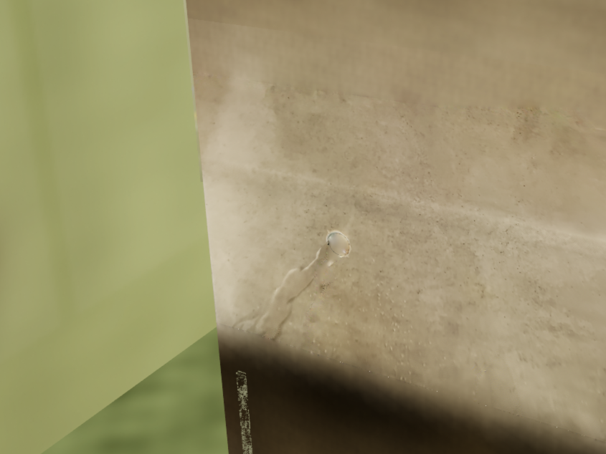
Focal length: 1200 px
### How far off is the surface at column 244, row 439 from the surface at column 249, row 414?
0.2 feet

### Distance of the surface at column 245, row 378 from the lens?
6.8 feet

### From the camera, how far is the surface at column 244, row 439?
7.1 feet

